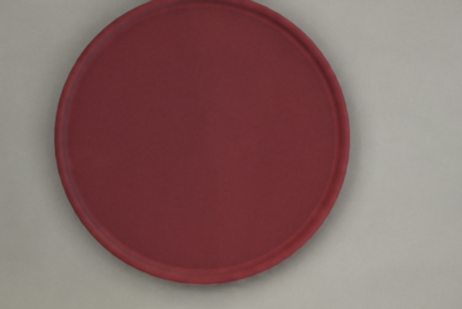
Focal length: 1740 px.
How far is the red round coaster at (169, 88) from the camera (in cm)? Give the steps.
Actual size ≈ 8.9 cm
Opposite edges: (54, 142), (349, 142)
Size in pixels = 349 − 54 = 295 px
Depth = focal length × actual size ÷ size in pixels = 1740 × 8.9 ÷ 295 = 52.5 cm
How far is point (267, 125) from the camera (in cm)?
53.0
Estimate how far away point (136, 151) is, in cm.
52.7
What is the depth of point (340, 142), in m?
0.530
